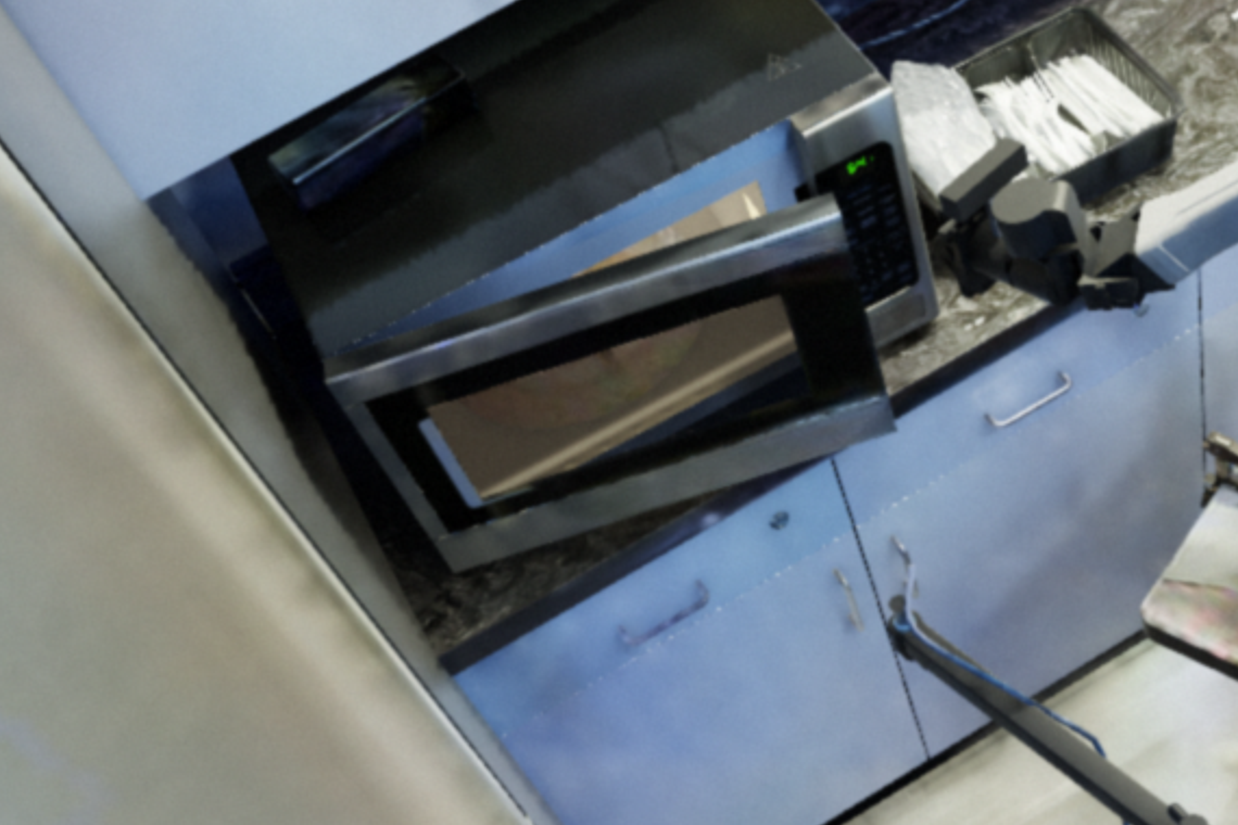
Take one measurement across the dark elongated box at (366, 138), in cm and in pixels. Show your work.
Actual size ~ 21.2 cm
Endpoints: (284, 190), (465, 76)
Size in pixels = sqrt((465 - 284)**2 + (190 - 76)**2) = 214 px
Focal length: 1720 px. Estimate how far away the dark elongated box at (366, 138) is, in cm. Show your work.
Depth = focal length * actual size / size in pixels = 1720 * 21.2 / 214 = 170.4 cm
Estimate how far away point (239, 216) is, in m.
2.044
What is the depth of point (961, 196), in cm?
156.3
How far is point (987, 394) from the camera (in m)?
1.979
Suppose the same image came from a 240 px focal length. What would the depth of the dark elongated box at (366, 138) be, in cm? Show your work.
Depth = focal length * actual size / size in pixels = 240 * 21.2 / 214 = 23.8 cm
